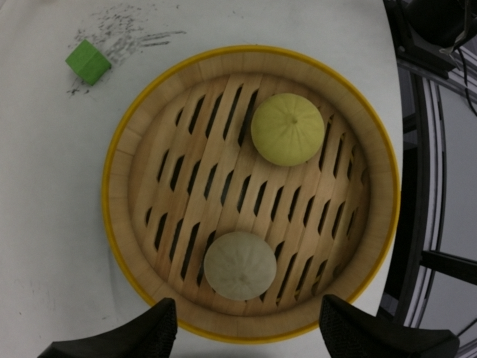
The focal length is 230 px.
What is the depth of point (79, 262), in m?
0.201
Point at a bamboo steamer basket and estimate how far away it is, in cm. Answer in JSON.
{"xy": [141, 166], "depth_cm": 18.1}
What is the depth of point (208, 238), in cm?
20.5
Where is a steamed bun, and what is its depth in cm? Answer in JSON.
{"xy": [247, 274], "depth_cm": 13.8}
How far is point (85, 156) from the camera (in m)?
0.208
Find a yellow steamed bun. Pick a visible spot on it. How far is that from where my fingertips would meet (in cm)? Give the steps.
Where the fingertips would meet: pixel (249, 315), depth ≈ 10.4 cm
Yellow steamed bun: pixel (291, 134), depth ≈ 14.7 cm
Forward = object depth - fingertip depth = 14.7 - 10.4 = 4.3 cm
Right of the fingertips ≈ 2.9 cm
Down from the fingertips ≈ -9.7 cm
Straight-line distance = √(forward² + right² + down²) = √(4.3² + 2.9² + (-9.7)²) = 11.0 cm
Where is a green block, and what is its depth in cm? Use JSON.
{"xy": [90, 68], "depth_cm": 19.0}
